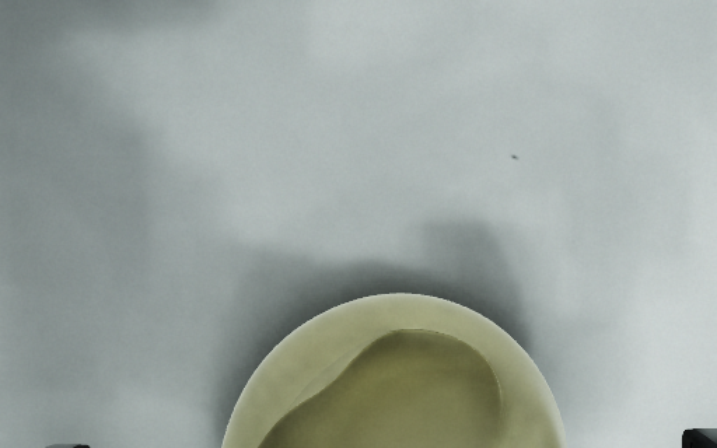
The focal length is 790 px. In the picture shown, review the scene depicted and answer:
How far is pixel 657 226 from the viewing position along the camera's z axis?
6.18 inches

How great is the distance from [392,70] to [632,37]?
4.8 cm

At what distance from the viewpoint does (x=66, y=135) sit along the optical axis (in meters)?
0.160

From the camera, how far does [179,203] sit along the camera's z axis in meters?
0.159

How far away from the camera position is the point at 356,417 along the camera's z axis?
140 millimetres

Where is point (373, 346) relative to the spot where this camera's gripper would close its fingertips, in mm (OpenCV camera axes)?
(-1, -17, 26)

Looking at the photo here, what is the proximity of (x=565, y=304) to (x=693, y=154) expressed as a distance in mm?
39

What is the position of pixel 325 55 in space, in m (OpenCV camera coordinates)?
(-0.007, -0.034, 0.159)

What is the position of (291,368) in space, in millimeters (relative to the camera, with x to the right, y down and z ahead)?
(-11, 24, 133)

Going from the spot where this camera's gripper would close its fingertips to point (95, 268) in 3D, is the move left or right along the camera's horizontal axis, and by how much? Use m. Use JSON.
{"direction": "left", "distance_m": 0.056}

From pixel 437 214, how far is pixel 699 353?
58mm

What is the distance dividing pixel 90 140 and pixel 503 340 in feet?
0.297

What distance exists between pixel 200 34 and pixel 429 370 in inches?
3.15

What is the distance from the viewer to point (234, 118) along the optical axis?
0.523ft

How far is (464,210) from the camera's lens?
15.8cm

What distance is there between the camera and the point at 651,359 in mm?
156

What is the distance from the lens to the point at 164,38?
16.0 centimetres

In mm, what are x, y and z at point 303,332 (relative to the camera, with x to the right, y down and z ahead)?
(-10, 19, 138)

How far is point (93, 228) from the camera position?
0.523 ft

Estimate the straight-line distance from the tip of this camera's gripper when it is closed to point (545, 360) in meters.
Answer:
0.050
